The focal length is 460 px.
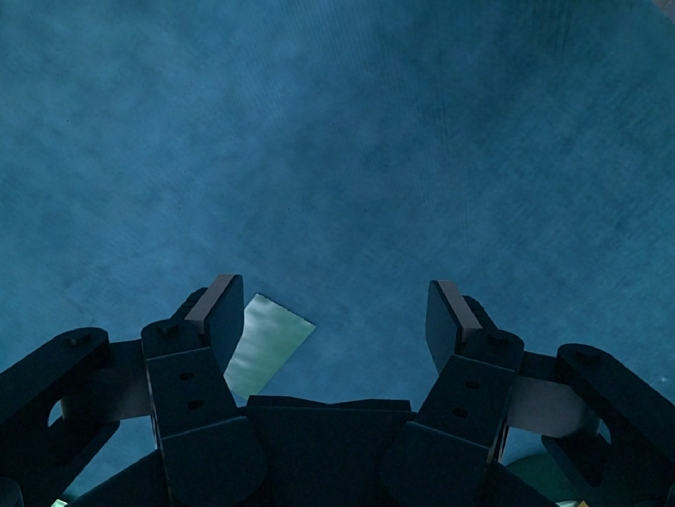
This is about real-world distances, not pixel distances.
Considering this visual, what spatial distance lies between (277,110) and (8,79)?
160 millimetres

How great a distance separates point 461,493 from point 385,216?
24.7 centimetres

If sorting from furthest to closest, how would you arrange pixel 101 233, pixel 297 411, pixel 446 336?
pixel 101 233
pixel 446 336
pixel 297 411

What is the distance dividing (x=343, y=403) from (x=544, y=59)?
0.259 metres

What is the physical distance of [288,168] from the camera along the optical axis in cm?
28.7

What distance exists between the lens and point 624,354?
1.073 feet

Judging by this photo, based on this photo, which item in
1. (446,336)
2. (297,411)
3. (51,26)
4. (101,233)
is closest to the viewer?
(297,411)

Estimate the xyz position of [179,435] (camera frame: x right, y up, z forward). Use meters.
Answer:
(-0.022, -0.026, 0.064)

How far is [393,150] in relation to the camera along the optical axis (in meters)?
0.283

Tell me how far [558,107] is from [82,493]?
17.69 inches

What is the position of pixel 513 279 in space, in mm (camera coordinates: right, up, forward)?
(119, -17, 309)

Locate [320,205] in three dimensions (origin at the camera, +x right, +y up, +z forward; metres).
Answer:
(-0.011, 0.031, 0.294)

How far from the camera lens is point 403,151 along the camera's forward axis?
0.283 metres

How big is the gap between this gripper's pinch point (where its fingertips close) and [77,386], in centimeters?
7.8

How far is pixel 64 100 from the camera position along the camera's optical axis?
0.274 m

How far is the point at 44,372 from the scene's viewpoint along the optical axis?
0.090 m

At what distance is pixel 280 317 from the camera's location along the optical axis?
31.7 cm

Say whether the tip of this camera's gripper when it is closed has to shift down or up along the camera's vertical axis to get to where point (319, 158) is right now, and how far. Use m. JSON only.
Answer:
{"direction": "up", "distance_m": 0.077}

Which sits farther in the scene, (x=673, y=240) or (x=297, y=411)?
(x=673, y=240)

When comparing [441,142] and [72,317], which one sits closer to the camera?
[441,142]

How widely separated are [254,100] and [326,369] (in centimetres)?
19.0

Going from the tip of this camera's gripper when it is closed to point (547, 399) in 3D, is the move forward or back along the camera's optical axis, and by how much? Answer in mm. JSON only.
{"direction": "back", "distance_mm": 51}

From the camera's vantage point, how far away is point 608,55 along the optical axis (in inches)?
10.49

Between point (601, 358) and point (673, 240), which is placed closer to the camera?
point (601, 358)

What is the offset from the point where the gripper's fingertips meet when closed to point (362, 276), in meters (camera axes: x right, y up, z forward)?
(0.018, 0.002, 0.155)

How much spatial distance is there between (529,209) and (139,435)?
0.327 meters

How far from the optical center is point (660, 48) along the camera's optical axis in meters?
0.265
